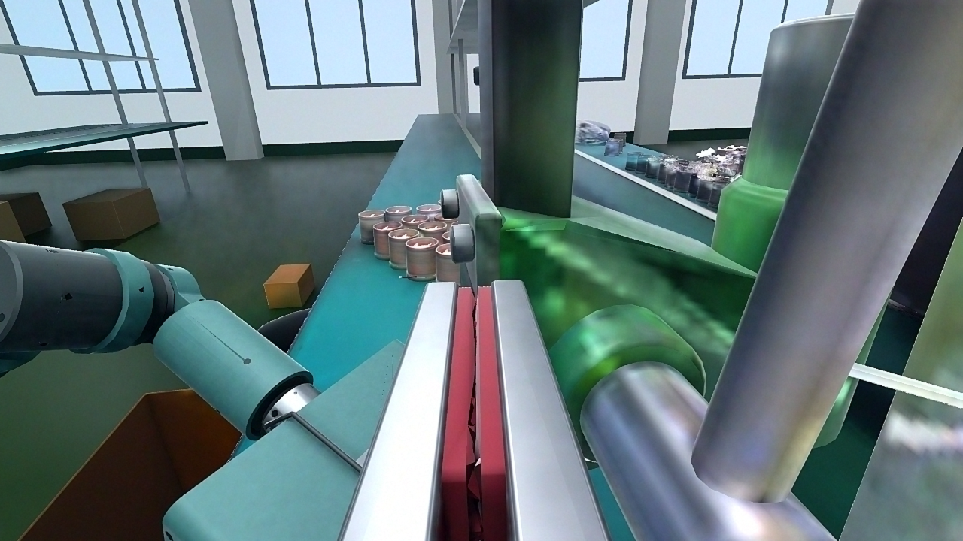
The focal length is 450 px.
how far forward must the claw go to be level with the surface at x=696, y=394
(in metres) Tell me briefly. Approximately 0.019 m.
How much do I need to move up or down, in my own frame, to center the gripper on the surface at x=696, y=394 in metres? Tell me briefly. It's 0.027 m down.
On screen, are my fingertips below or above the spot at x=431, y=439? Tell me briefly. In the image, the fingertips are above the spot at x=431, y=439.
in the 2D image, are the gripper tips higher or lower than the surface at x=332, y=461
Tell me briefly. In the 2D image, the gripper tips appear higher than the surface at x=332, y=461.
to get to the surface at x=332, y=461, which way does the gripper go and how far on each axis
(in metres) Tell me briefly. The fingertips need to go 0.071 m to the left, 0.129 m down and 0.105 m forward.
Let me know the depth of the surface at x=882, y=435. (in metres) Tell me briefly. That's 0.192 m.
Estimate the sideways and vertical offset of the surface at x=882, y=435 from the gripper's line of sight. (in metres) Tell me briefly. I'd say 0.175 m to the right and 0.098 m down.
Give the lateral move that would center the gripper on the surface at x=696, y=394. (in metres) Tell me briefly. 0.051 m to the right, more or less.
